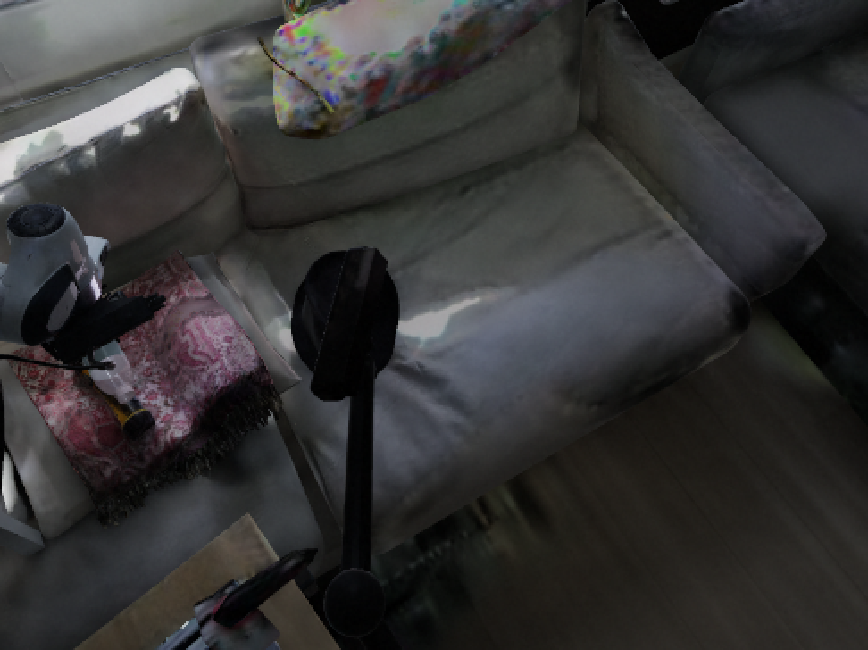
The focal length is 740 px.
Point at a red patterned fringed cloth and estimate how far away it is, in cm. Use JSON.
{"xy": [211, 350], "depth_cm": 126.1}
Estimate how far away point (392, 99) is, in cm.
130.1
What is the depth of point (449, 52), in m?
1.32
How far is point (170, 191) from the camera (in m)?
1.39
